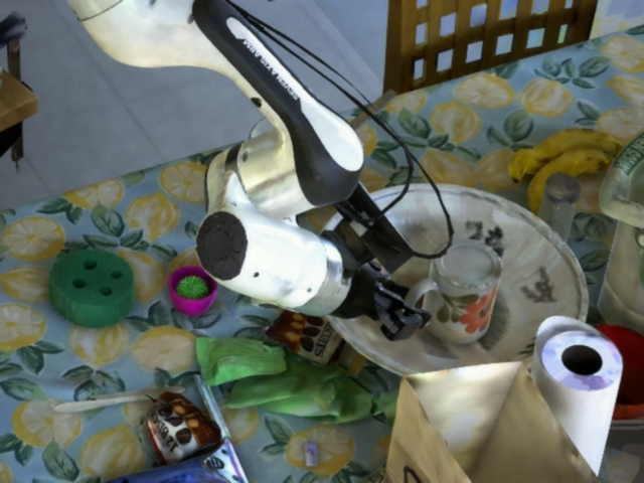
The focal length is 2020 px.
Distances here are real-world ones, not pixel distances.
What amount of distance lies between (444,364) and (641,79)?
65.4 centimetres

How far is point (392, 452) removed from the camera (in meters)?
2.064

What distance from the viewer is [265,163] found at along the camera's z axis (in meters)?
2.136

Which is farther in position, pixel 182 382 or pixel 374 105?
pixel 374 105

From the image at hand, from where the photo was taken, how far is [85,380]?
2.320 metres

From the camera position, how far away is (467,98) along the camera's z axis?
9.044 ft

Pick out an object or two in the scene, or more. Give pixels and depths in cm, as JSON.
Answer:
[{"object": "white mug", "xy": [458, 302], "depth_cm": 236.1}, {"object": "knife", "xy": [112, 397], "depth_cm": 230.2}, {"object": "brown snack wrapper", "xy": [166, 423], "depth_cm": 224.4}, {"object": "round green sponge", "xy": [72, 293], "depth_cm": 236.4}]

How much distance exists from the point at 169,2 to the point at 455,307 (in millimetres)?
535

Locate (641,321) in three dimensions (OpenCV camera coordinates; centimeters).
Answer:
(38.4, 9.6, 242.4)

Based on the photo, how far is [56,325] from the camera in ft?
7.799

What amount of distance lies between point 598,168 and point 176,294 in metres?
0.613

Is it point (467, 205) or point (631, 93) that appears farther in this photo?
point (631, 93)

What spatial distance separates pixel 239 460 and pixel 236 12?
0.503m

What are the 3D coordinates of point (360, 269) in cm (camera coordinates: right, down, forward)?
(4.3, 3.1, 224.9)

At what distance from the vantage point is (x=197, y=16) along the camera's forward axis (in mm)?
2075

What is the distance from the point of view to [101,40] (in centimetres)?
209.9

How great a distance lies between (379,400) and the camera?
233.7cm

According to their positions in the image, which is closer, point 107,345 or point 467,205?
point 107,345
